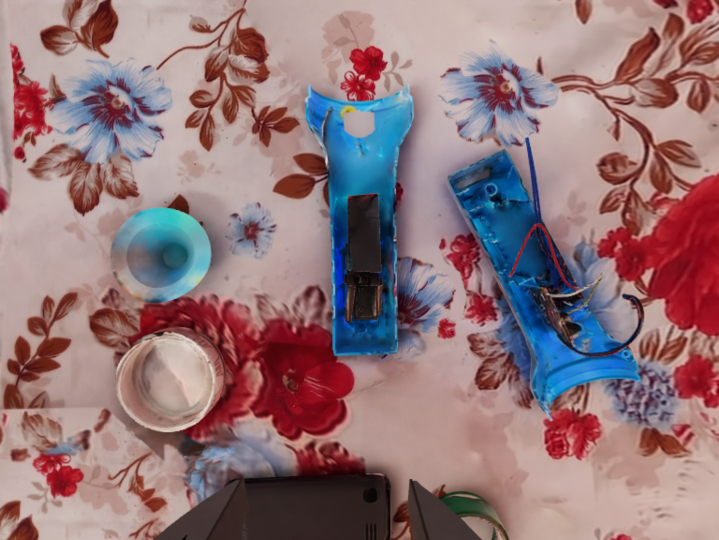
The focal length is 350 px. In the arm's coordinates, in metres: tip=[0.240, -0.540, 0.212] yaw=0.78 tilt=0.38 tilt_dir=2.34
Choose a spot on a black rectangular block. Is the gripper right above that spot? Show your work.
Black rectangular block: pixel (361, 259)
Going straight down, the gripper lands at: (345, 359)
Error right in the image ~ 0.010 m
Error up in the image ~ 0.066 m
Image right, in the arm's axes = (cos(yaw), sin(yaw)) = (cos(0.78), sin(0.78)) = (0.711, 0.703)
Image up, in the arm's axes = (-sin(yaw), cos(yaw)) = (-0.703, 0.711)
Move = error right * image right + error up * image up = 0.010 * (0.711, 0.703) + 0.066 * (-0.703, 0.711) = (-0.039, 0.054) m
New position = tip + move = (0.240, -0.540) + (-0.039, 0.054) = (0.201, -0.486) m
Distance to move = sqrt((-0.039)**2 + 0.054**2) = 0.067 m
Lined up (within 0.02 m)? 0.067 >= 0.02, so no
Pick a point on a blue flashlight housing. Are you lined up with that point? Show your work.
Blue flashlight housing: pixel (581, 342)
Going straight down, the gripper lands at: (345, 359)
Error right in the image ~ 0.147 m
Error up in the image ~ 0.014 m
Image right, in the arm's axes = (cos(yaw), sin(yaw)) = (cos(0.78), sin(0.78)) = (0.711, 0.703)
Image up, in the arm's axes = (-sin(yaw), cos(yaw)) = (-0.703, 0.711)
Move = error right * image right + error up * image up = 0.147 * (0.711, 0.703) + 0.014 * (-0.703, 0.711) = (0.095, 0.113) m
New position = tip + move = (0.240, -0.540) + (0.095, 0.113) = (0.335, -0.427) m
Distance to move = sqrt(0.095**2 + 0.113**2) = 0.148 m
Lined up (within 0.02 m)? 0.148 >= 0.02, so no
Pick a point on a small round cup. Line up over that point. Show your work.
Small round cup: pixel (146, 242)
Going straight down, the gripper lands at: (345, 359)
Error right in the image ~ -0.116 m
Error up in the image ~ 0.076 m
Image right, in the arm's axes = (cos(yaw), sin(yaw)) = (cos(0.78), sin(0.78)) = (0.711, 0.703)
Image up, in the arm's axes = (-sin(yaw), cos(yaw)) = (-0.703, 0.711)
Move = error right * image right + error up * image up = -0.116 * (0.711, 0.703) + 0.076 * (-0.703, 0.711) = (-0.136, -0.028) m
New position = tip + move = (0.240, -0.540) + (-0.136, -0.028) = (0.104, -0.568) m
Distance to move = sqrt((-0.136)**2 + (-0.028)**2) = 0.139 m
Lined up already (within 0.02 m)? 0.139 >= 0.02, so no
